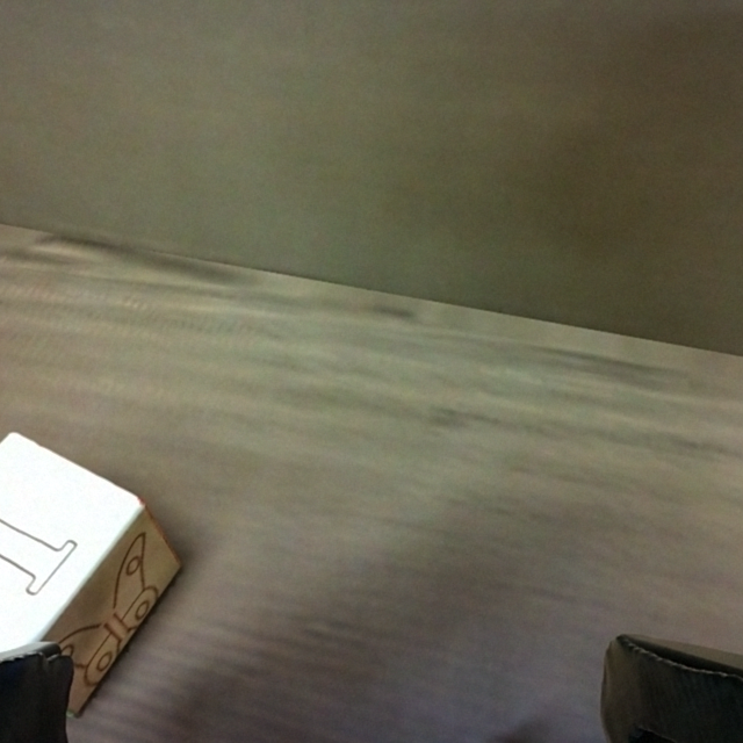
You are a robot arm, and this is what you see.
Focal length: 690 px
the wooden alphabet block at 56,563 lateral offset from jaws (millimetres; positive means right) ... -44
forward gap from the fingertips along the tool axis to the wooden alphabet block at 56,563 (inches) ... 0.8
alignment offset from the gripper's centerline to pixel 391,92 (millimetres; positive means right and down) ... 8, -89
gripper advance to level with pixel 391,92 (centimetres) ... 6.4
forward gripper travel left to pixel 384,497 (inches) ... 2.4
